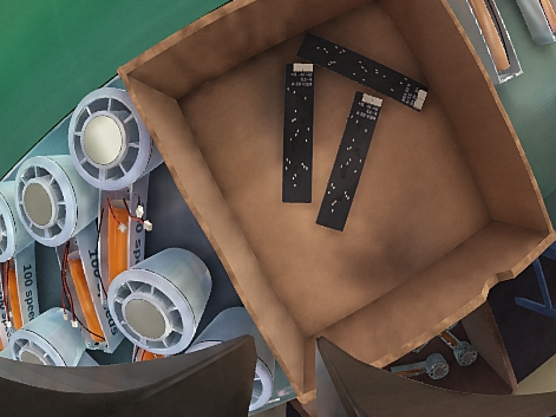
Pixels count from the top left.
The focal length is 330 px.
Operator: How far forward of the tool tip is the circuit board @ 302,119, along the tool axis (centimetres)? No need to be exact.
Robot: approx. 15 cm
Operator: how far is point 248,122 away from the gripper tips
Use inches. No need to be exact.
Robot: approx. 6 in
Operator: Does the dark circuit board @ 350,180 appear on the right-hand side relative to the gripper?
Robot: yes
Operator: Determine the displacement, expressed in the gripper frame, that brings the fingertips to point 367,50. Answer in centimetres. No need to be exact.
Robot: right by 5 cm / up by 8 cm / forward by 17 cm
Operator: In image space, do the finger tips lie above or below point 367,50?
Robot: below
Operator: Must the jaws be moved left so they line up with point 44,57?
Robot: yes
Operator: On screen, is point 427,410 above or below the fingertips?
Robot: below
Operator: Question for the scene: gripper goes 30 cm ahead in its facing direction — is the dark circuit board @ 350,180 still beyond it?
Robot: no
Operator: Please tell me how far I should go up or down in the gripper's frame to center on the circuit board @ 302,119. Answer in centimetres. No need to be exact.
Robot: up by 3 cm
